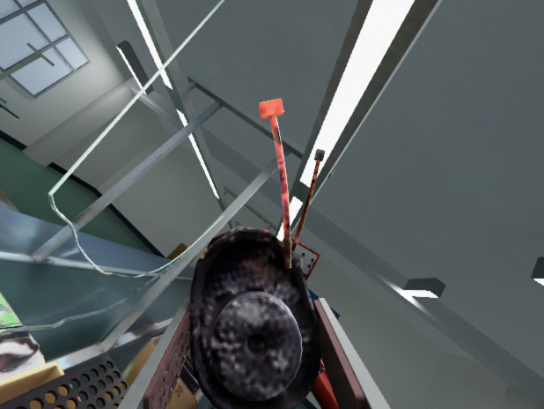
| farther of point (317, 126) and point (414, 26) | point (317, 126) |
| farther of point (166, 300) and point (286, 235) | point (166, 300) |
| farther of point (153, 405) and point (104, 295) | point (104, 295) |
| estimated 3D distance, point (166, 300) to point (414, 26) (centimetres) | 175.0 |
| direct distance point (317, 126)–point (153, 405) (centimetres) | 59.8 |
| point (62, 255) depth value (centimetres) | 99.0 |
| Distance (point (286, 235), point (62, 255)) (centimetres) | 135.8 |
